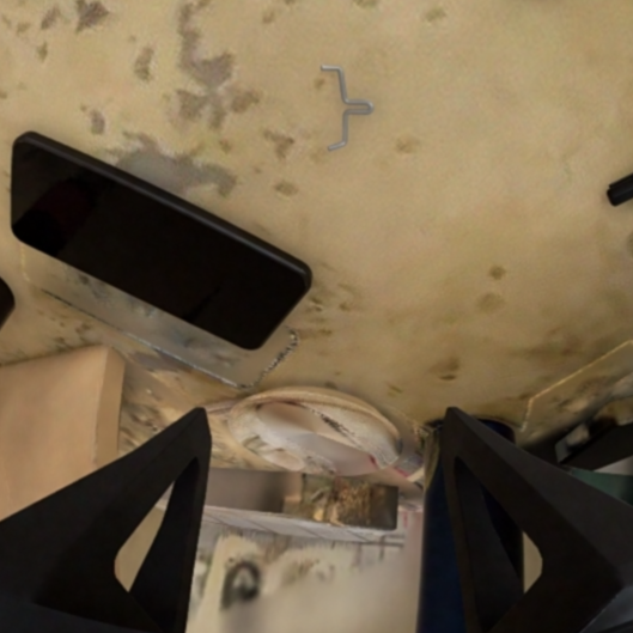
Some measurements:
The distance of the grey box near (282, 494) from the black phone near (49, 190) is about 34.1 centimeters.
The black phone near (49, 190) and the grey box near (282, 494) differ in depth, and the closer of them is the black phone.
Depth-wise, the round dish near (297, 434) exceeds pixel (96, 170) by 16.2 centimeters.
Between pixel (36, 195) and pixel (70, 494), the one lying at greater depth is pixel (36, 195).
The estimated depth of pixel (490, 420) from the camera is 27.8 centimeters.
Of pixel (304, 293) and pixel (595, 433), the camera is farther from pixel (595, 433).
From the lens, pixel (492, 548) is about 8.5 centimeters away.
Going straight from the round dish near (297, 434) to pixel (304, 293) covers 16.4 centimeters.
